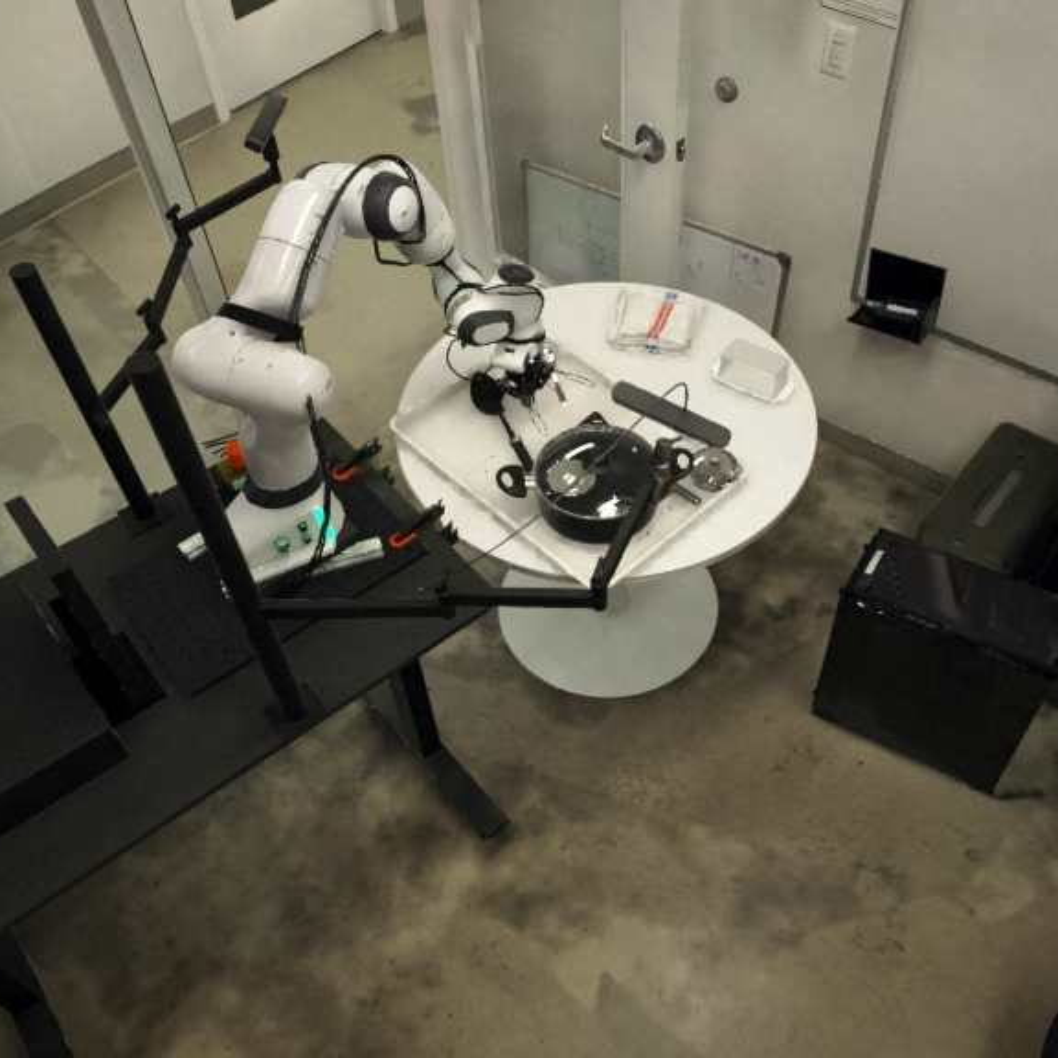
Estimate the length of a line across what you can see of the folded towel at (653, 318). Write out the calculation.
Actual span ≈ 16.5 cm
Endpoints: (615, 315), (686, 322)
Span in pixels = √((686 - 615)² + (322 - 315)²) = 71 px
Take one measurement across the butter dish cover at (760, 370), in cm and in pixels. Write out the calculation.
Actual span ≈ 15.6 cm
Endpoints: (720, 354), (786, 381)
Span in pixels = √((786 - 720)² + (381 - 354)²) = 71 px
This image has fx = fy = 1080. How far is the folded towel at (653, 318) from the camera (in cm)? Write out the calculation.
Depth = focal length · actual span / span in pixels = 1080 · 16.5 / 71 = 251.0 cm
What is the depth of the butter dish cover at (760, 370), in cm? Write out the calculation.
Depth = focal length · actual span / span in pixels = 1080 · 15.6 / 71 = 237.3 cm
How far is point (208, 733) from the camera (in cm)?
166.5
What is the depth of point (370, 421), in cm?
336.0
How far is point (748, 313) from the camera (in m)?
3.09
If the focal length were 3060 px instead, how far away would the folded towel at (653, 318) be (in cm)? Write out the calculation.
Depth = focal length · actual span / span in pixels = 3060 · 16.5 / 71 = 711.1 cm
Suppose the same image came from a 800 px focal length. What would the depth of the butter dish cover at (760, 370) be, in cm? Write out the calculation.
Depth = focal length · actual span / span in pixels = 800 · 15.6 / 71 = 175.8 cm
